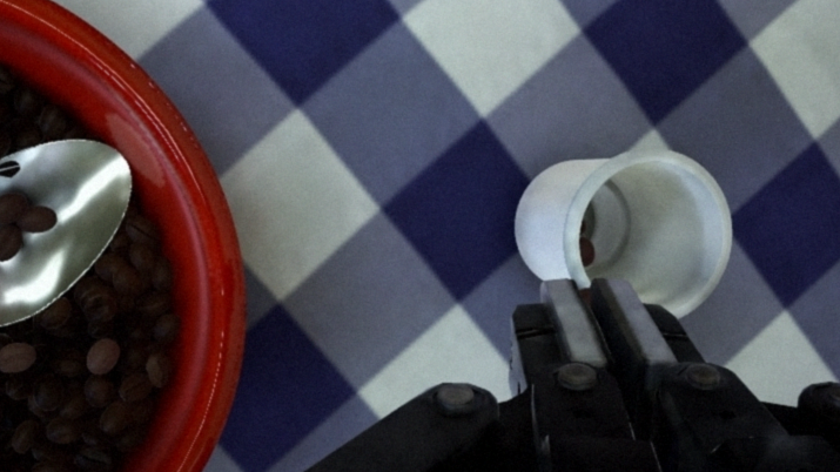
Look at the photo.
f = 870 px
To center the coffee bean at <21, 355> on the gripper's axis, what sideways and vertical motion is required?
13.4 cm left, 3.1 cm down
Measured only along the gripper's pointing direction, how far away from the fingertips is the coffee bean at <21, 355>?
4.2 cm
